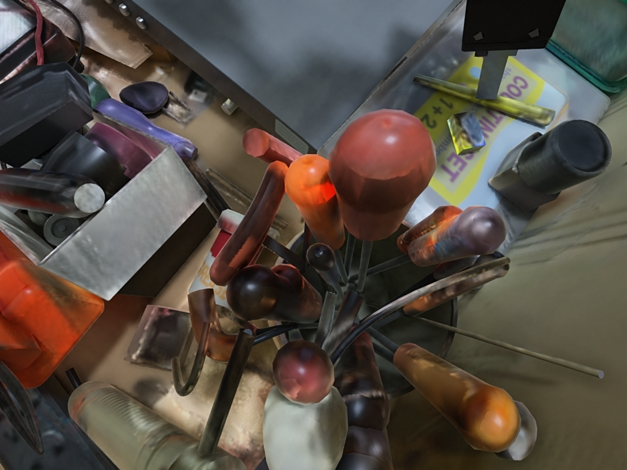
[INFO] measured depth of the screwdriver seen at (370, 161): 4.0 inches
[INFO] measured depth of the surface at (119, 288): 9.0 inches
[INFO] measured depth of the surface at (66, 214): 7.2 inches
[INFO] measured depth of the surface at (423, 208): 11.2 inches
[INFO] measured depth of the surface at (315, 97): 12.0 inches
[INFO] measured depth of the surface at (39, 353): 7.8 inches
